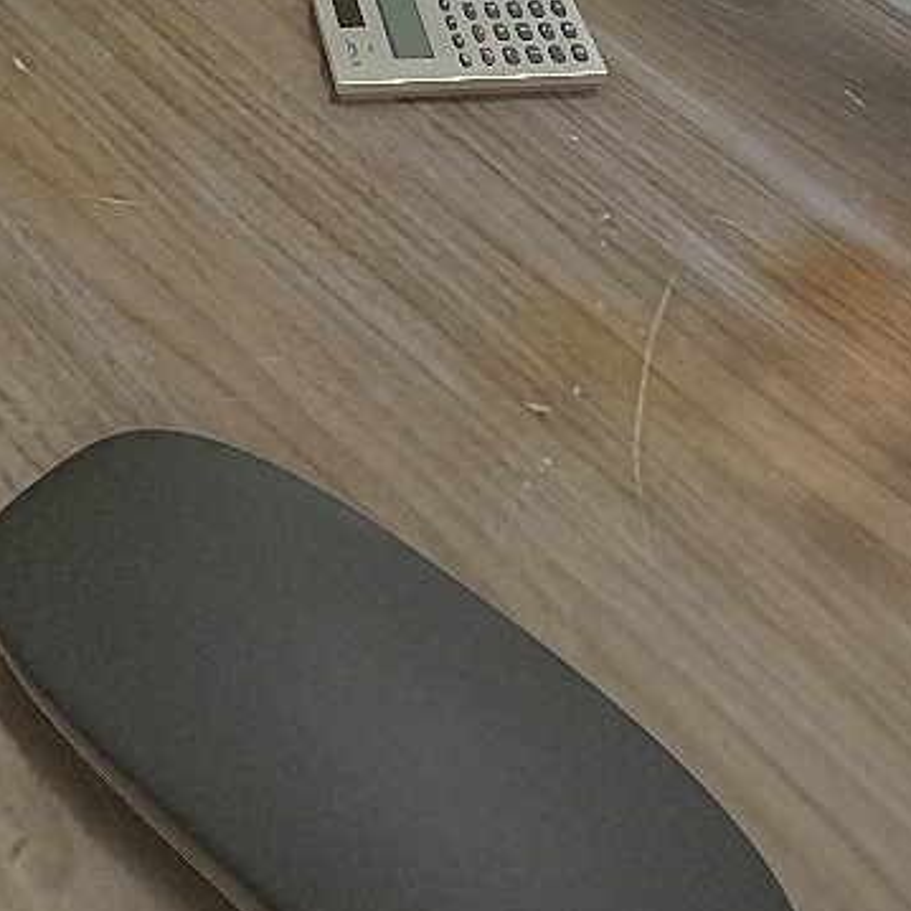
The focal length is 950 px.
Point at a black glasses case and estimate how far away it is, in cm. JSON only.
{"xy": [569, 853], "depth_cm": 14.6}
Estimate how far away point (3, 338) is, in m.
0.232
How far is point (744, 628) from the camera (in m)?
0.211
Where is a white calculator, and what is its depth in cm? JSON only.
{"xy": [425, 26], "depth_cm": 30.0}
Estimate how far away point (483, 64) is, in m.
0.293
